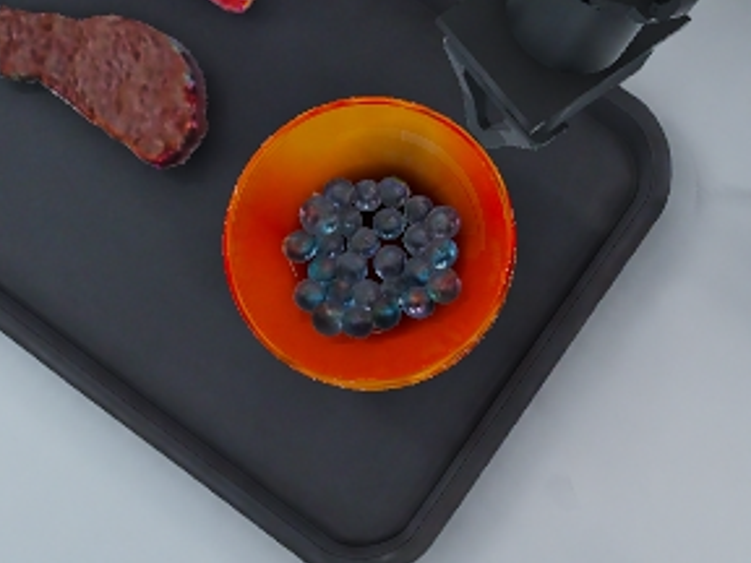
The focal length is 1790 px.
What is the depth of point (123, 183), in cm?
103.4
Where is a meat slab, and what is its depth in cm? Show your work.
Position in the image: (97, 66)
Opposite edges: (0, 6), (208, 129)
Apparent size = √((208 - 0)² + (129 - 6)²) = 242 px
Real size ≈ 14.5 cm
Depth = focal length × real size / apparent size = 1790 × 14.5 / 242 = 107.3 cm
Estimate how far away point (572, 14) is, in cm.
74.4
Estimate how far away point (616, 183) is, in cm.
101.2
